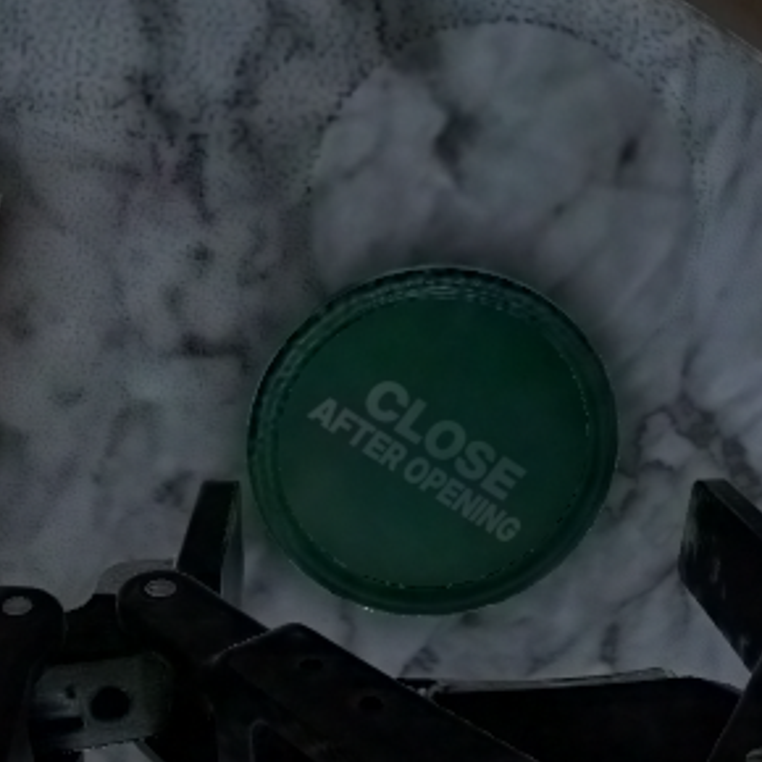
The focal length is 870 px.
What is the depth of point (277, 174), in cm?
18.6
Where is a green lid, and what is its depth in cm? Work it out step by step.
Position in the image: (398, 474)
Edge pixels: (246, 440), (619, 440)
Apparent size = 619 - 246 = 373 px
True size ~ 8.7 cm
Depth = focal length * true size / apparent size = 870 * 8.7 / 373 = 20.3 cm
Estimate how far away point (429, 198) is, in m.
0.189
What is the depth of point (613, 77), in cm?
18.3
